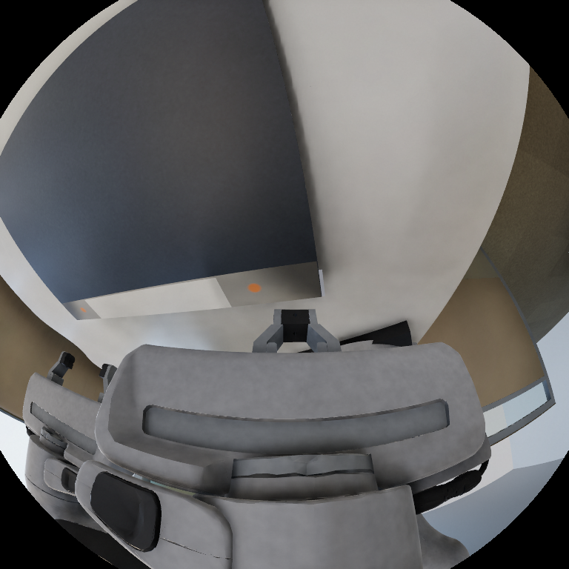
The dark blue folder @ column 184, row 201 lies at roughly 12.8 centimetres from the camera.
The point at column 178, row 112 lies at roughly 8.9 centimetres from the camera.
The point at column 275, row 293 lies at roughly 18.5 centimetres from the camera.
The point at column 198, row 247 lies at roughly 15.4 centimetres from the camera.
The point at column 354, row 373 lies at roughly 10.0 centimetres from the camera.
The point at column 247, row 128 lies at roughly 9.9 centimetres from the camera.
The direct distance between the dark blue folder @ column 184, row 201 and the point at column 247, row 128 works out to 6.0 centimetres.
